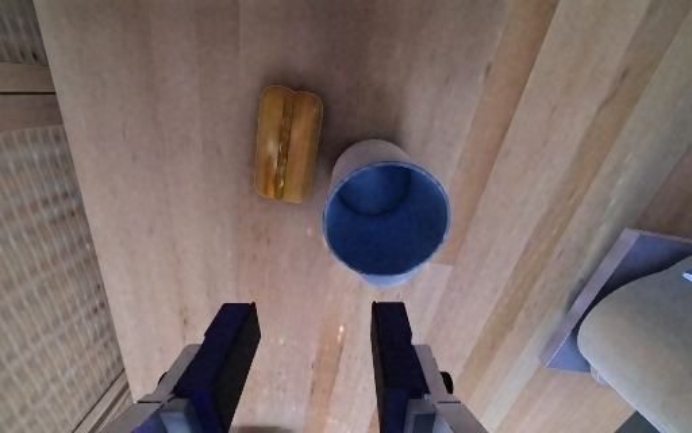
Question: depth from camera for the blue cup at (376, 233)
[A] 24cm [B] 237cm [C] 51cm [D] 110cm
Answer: A

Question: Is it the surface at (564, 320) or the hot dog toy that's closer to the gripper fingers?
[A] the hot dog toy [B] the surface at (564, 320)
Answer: A

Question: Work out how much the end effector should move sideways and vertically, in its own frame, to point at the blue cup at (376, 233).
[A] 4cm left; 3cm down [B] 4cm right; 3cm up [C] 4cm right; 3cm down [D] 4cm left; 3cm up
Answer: C

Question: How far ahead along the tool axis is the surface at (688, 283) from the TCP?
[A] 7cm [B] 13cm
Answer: B

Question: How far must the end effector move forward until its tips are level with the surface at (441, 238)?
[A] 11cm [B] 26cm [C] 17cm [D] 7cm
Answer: D

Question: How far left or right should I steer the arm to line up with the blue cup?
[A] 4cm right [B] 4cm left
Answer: A

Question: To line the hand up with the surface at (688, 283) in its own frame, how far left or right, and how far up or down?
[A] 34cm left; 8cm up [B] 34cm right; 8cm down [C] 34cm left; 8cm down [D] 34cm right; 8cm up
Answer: B

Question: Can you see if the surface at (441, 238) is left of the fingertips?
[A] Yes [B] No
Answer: B

